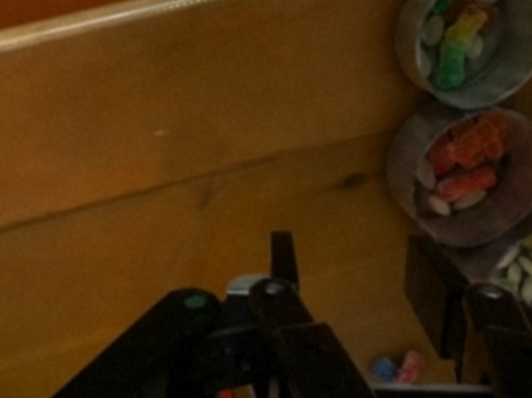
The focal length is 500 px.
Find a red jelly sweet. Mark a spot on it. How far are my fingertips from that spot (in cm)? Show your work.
Where the fingertips would meet: pixel (347, 260), depth ≈ 16.7 cm
Red jelly sweet: pixel (458, 189), depth ≈ 26.6 cm
Ahead = object depth - fingertip depth = 26.6 - 16.7 = 9.9 cm
Right of the fingertips ≈ 7.8 cm
Down from the fingertips ≈ -1.6 cm
Total distance = √(ahead² + right² + down²) = √(9.9² + 7.8² + (-1.6)²) = 12.7 cm
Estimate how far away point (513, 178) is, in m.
0.266
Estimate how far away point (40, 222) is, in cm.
24.4
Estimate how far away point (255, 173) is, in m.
0.254
